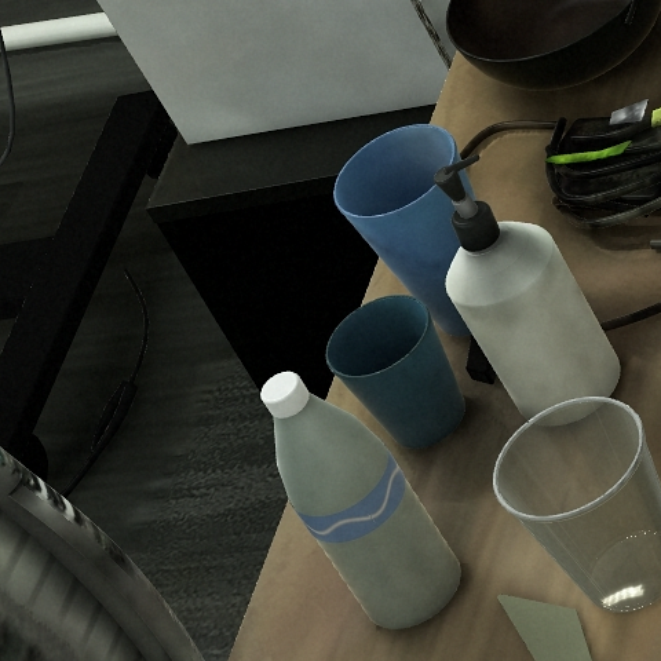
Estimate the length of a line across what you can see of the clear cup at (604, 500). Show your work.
Real size: about 8.3 cm
Opposite edges: (548, 552), (651, 457)
Size in the image = sqrt((651 - 548)^2 + (552 - 457)^2) = 140 px
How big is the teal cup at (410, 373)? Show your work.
Real size: about 10.1 cm
Opposite edges: (354, 311), (457, 425)
Size in the image = sqrt((457 - 354)^2 + (425 - 311)^2) = 154 px
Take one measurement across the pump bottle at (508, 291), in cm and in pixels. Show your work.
Real size: about 7.4 cm
Opposite edges: (461, 318), (564, 260)
Size in the image = sqrt((564 - 461)^2 + (318 - 260)^2) = 118 px
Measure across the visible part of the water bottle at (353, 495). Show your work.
Real size: about 6.8 cm
Opposite edges: (306, 527), (399, 465)
Size in the image = sqrt((399 - 306)^2 + (527 - 465)^2) = 112 px
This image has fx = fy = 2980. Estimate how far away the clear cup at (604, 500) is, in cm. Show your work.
Distance = focal length * real size / size in the image = 2980 * 8.3 / 140 = 176.7 cm
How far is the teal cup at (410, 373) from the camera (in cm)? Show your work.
Distance = focal length * real size / size in the image = 2980 * 10.1 / 154 = 195.4 cm
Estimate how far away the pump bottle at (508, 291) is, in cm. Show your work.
Distance = focal length * real size / size in the image = 2980 * 7.4 / 118 = 186.9 cm
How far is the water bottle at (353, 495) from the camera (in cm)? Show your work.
Distance = focal length * real size / size in the image = 2980 * 6.8 / 112 = 180.9 cm
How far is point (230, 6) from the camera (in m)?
2.65
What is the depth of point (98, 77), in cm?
394.6
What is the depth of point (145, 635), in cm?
194.3
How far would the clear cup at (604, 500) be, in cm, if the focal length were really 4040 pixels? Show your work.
Distance = focal length * real size / size in the image = 4040 * 8.3 / 140 = 239.5 cm
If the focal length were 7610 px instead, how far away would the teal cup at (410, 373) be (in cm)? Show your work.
Distance = focal length * real size / size in the image = 7610 * 10.1 / 154 = 499.1 cm
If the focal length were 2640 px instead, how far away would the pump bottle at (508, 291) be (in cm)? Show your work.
Distance = focal length * real size / size in the image = 2640 * 7.4 / 118 = 165.6 cm
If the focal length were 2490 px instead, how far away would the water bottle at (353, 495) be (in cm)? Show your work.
Distance = focal length * real size / size in the image = 2490 * 6.8 / 112 = 151.2 cm
